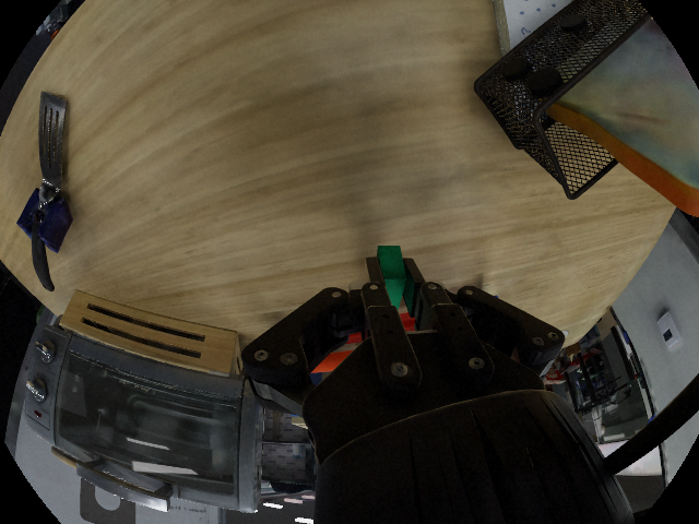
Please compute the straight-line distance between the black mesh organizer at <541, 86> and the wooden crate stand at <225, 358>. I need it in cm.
38.9cm.
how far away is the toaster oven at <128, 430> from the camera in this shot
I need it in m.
0.203m.
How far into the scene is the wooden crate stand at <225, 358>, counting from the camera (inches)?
12.1in.
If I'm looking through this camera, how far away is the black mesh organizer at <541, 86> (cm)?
7.2cm.
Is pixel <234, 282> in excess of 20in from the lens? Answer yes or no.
No.
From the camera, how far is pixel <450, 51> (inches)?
4.5in.
